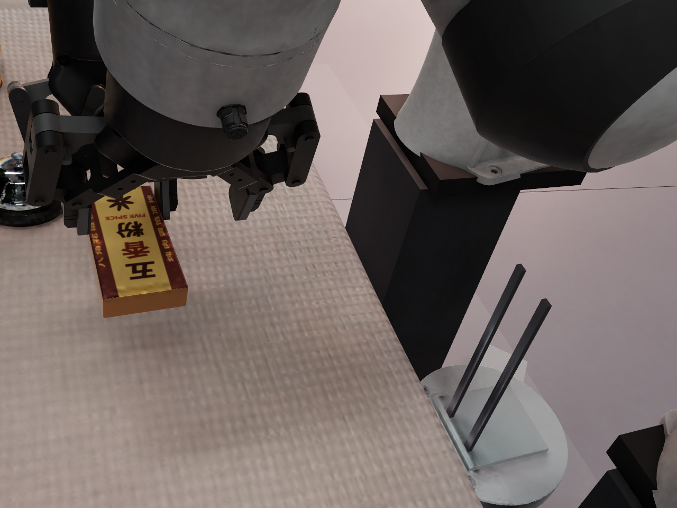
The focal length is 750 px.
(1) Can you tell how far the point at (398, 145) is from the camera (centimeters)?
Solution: 88.8 cm
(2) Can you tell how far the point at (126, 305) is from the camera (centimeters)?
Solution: 49.8 cm
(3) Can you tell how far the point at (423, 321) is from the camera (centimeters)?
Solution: 101.4 cm
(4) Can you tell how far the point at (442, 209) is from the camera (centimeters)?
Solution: 86.6 cm
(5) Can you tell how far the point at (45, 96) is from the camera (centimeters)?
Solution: 49.9 cm
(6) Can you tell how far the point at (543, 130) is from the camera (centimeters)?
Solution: 22.2 cm
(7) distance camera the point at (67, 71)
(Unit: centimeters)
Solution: 49.2 cm
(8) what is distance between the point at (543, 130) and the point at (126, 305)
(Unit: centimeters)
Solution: 34.9 cm
